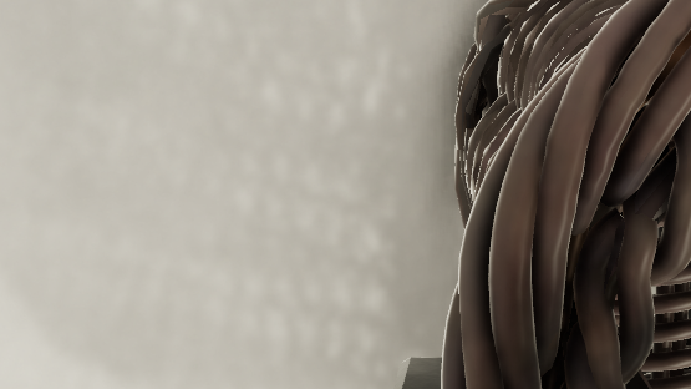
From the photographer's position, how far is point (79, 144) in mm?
189

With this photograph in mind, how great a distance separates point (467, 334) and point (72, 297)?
0.393 feet

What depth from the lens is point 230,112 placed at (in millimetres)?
192

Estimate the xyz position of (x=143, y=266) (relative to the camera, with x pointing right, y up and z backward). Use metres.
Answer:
(-0.033, -0.012, -0.200)

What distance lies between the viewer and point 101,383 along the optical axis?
20.7 centimetres

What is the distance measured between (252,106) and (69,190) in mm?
32

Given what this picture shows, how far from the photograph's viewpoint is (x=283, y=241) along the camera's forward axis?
20.3 centimetres

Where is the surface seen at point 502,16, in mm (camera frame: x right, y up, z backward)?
(24, 27, -179)

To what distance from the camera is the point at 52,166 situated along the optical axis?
19.0cm

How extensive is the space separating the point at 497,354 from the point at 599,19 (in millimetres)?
54

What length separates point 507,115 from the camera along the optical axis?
0.16 metres

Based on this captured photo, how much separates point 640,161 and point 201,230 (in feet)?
0.40

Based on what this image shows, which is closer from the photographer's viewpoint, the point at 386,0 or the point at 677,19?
the point at 677,19

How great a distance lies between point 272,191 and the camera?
0.20 metres

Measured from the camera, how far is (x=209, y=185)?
19.6 centimetres

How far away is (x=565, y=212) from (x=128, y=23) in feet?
0.36

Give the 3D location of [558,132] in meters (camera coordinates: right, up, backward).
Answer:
(0.016, 0.005, -0.087)

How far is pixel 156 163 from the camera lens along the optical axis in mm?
193
